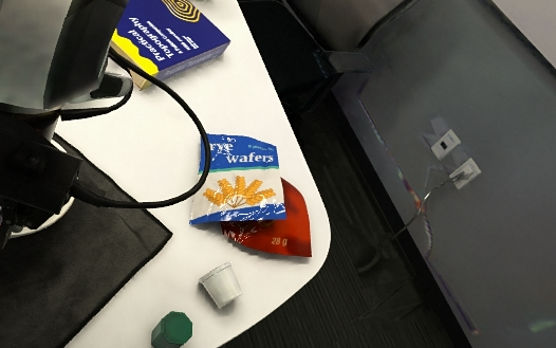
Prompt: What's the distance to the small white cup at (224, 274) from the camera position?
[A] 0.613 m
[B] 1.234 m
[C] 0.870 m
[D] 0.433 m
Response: [A] 0.613 m

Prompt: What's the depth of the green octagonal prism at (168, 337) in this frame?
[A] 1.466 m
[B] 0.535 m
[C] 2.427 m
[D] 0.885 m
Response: [B] 0.535 m

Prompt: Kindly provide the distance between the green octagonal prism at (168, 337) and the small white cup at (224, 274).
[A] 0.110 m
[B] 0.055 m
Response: [A] 0.110 m

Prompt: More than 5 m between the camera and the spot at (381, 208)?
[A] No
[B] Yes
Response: [A] No

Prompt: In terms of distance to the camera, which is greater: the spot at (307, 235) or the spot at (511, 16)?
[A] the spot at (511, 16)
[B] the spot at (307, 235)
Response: [A] the spot at (511, 16)

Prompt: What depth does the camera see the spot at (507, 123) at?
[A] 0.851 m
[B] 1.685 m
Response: [B] 1.685 m

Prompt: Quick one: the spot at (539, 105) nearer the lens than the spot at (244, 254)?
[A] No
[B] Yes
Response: [A] No

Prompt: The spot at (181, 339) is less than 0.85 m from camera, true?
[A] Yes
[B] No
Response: [A] Yes

